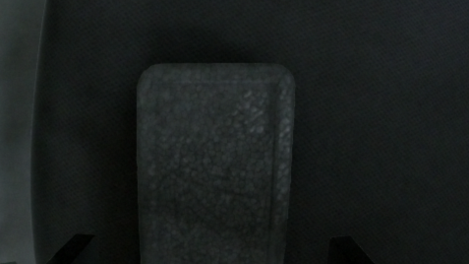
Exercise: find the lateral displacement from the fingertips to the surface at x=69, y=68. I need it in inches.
That's 2 inches to the left.
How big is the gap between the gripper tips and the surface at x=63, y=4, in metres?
Distance is 0.11 metres.
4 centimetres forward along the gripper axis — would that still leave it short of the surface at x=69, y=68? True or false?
False.
